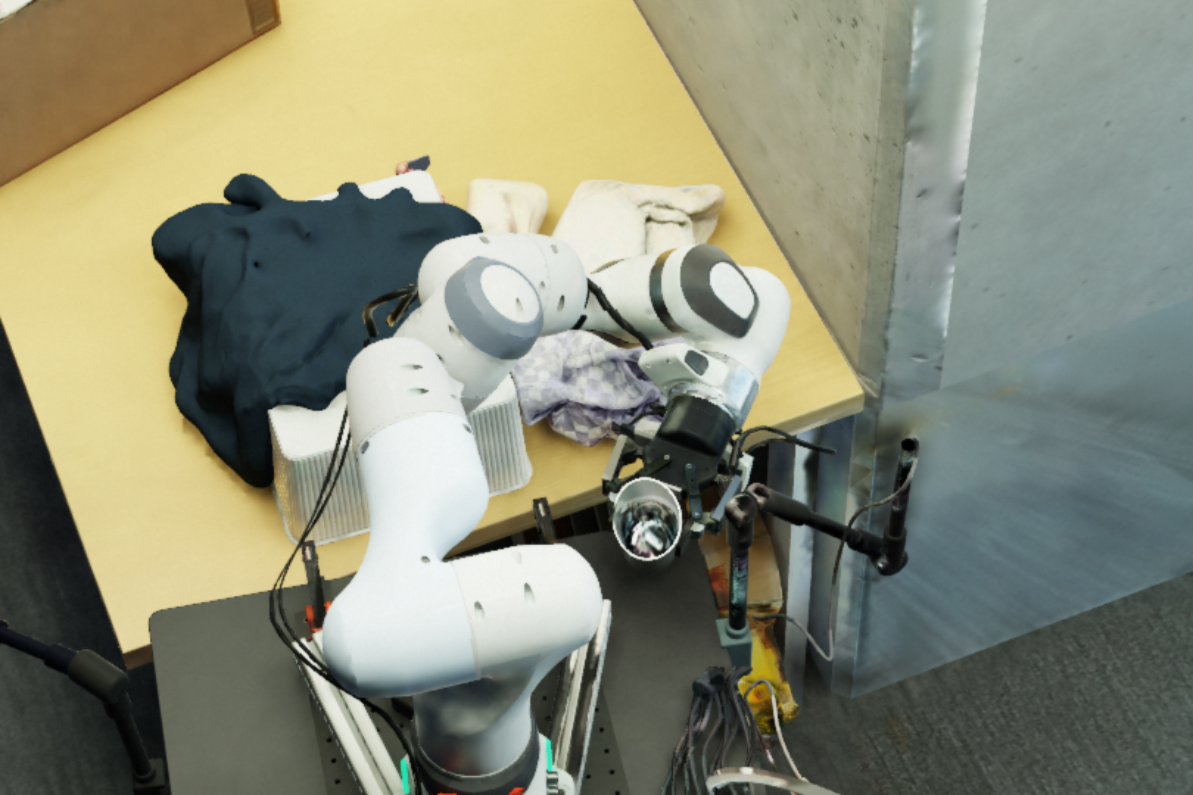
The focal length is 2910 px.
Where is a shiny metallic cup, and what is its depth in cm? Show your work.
Location: (635, 532)
Endpoints: (647, 478), (647, 572)
Size in the image = 572 - 478 = 94 px
Physical size ≈ 9.9 cm
Distance = focal length × physical size / size in the image = 2910 × 9.9 / 94 = 306.5 cm
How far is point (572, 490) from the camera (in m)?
3.346
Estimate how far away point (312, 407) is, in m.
3.237
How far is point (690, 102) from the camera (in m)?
3.688
